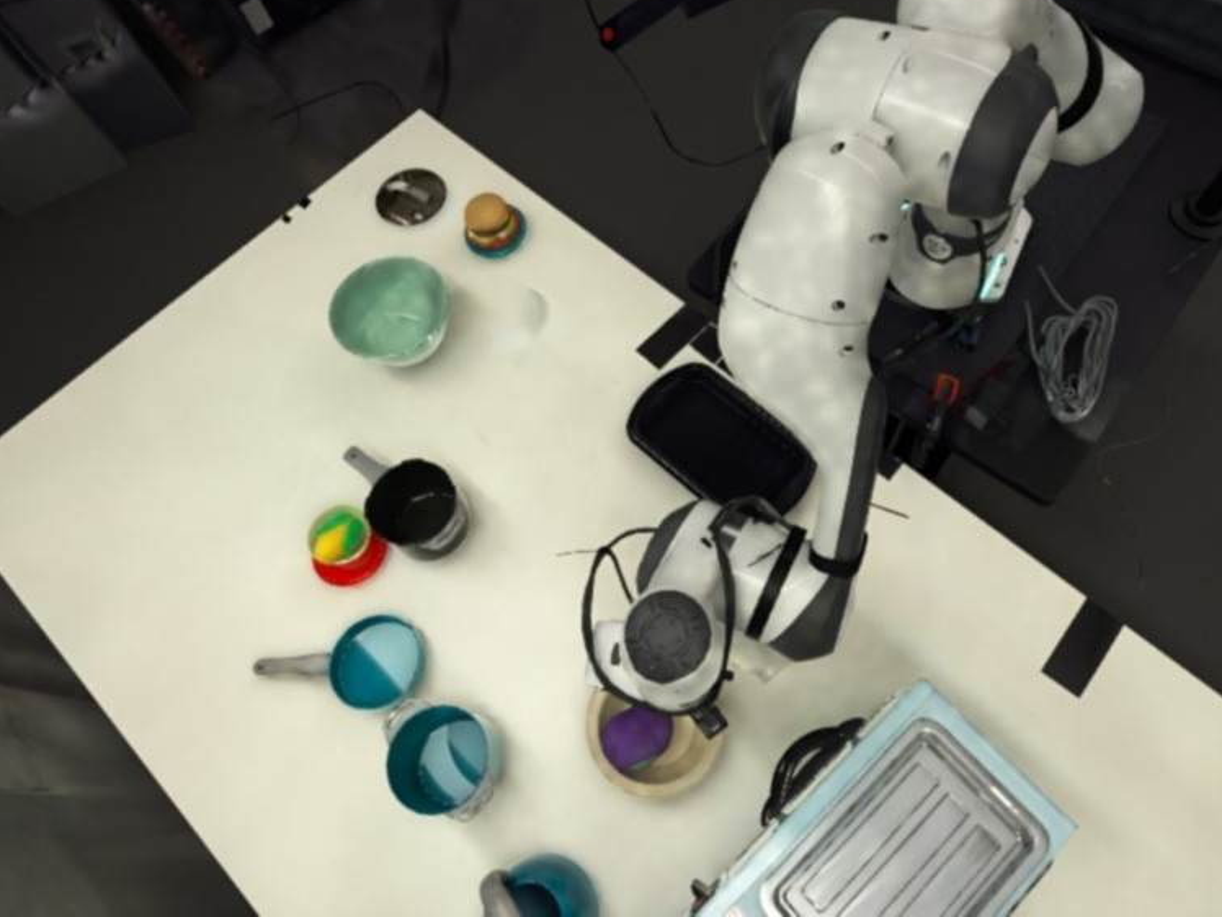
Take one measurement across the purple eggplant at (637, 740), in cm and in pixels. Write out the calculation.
Real size ≈ 7.4 cm
Opposite edges: (602, 730), (666, 749)
Apparent size = √((666 − 602)² + (749 − 730)²) = 67 px
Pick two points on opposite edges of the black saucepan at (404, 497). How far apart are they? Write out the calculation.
Real size ≈ 11.3 cm
Opposite edges: (367, 522), (445, 470)
Apparent size = √((445 − 367)² + (522 − 470)²) = 94 px
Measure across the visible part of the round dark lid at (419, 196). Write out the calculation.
Real size ≈ 11.4 cm
Opposite edges: (375, 196), (445, 196)
Apparent size = 445 − 375 = 70 px
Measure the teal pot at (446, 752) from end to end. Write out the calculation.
Real size ≈ 12.7 cm
Opposite edges: (387, 750), (499, 772)
Apparent size = √((499 − 387)² + (772 − 750)²) = 114 px
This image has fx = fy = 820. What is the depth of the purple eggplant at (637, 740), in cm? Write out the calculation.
Distance from the camera = focal length × real size / apparent size = 820 × 7.4 / 67 = 90.6 cm
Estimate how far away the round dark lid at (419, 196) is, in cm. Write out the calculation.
Distance from the camera = focal length × real size / apparent size = 820 × 11.4 / 70 = 133.5 cm
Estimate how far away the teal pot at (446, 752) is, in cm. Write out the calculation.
Distance from the camera = focal length × real size / apparent size = 820 × 12.7 / 114 = 91.4 cm
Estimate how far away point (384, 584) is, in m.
1.068
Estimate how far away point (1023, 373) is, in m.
1.124
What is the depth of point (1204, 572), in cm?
177.1
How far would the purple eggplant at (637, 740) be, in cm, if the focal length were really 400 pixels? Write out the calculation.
Distance from the camera = focal length × real size / apparent size = 400 × 7.4 / 67 = 44.2 cm
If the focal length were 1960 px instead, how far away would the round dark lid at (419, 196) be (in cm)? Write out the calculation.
Distance from the camera = focal length × real size / apparent size = 1960 × 11.4 / 70 = 319.2 cm
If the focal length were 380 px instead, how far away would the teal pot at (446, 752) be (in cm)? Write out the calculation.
Distance from the camera = focal length × real size / apparent size = 380 × 12.7 / 114 = 42.3 cm
